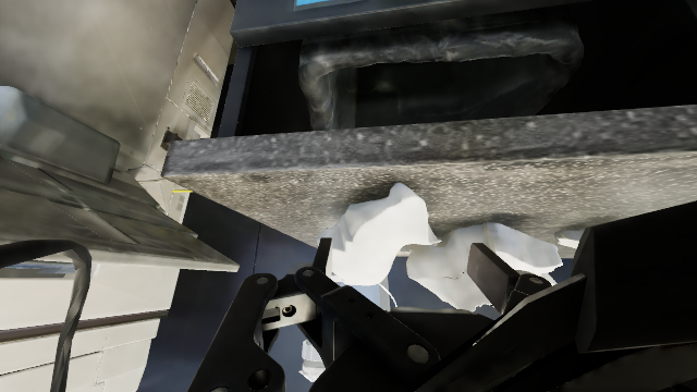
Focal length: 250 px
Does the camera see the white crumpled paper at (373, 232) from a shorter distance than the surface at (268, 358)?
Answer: No.
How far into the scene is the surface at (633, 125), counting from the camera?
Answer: 6.2 inches.
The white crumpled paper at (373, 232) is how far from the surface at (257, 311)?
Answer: 5.1 inches.
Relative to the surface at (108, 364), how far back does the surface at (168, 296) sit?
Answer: 5.0 inches.
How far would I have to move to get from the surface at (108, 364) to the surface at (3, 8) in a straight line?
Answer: 22.6 inches.
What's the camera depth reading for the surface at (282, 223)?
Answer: 14.4 inches.
